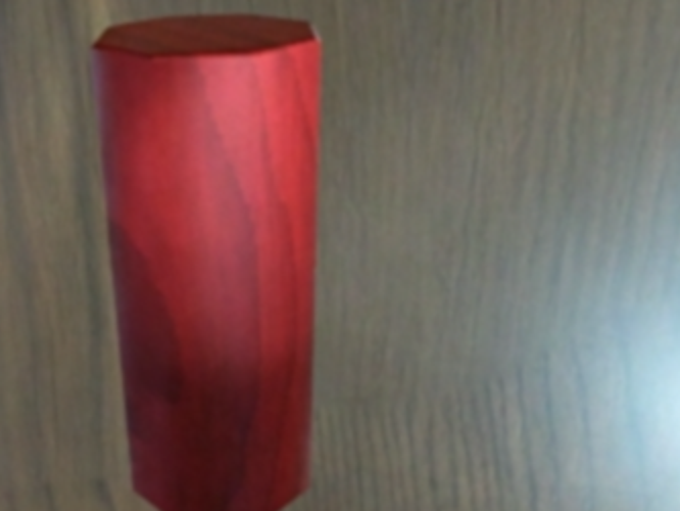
camera depth of the rod located at (223, 289) (inches) = 2
camera depth of the point at (305, 144) (inches) = 2
estimated depth of the point at (56, 315) (inches) = 11
the point at (239, 135) camera depth (inches) = 2
further back: the point at (250, 70) or the point at (23, 405) = point at (23, 405)
the point at (66, 291) z-depth (inches) = 11
the point at (489, 164) distance to camera (inches) = 10
